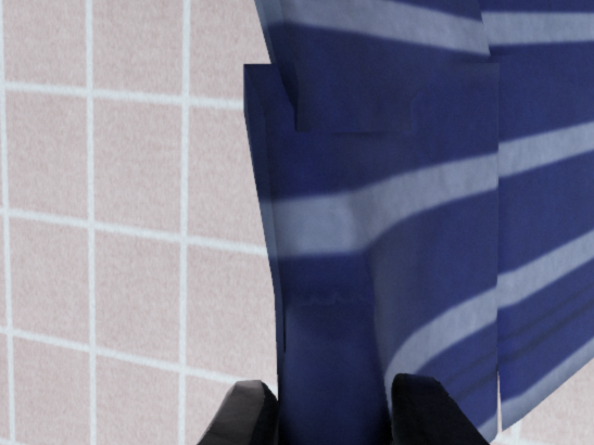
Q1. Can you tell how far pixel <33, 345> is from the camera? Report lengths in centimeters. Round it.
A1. approximately 36 cm

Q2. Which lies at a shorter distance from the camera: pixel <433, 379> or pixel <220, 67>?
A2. pixel <433, 379>

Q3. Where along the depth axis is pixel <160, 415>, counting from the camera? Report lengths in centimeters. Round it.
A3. approximately 34 cm

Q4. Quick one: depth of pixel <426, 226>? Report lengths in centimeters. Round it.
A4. approximately 15 cm

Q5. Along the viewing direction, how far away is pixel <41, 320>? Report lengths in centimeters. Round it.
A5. approximately 35 cm

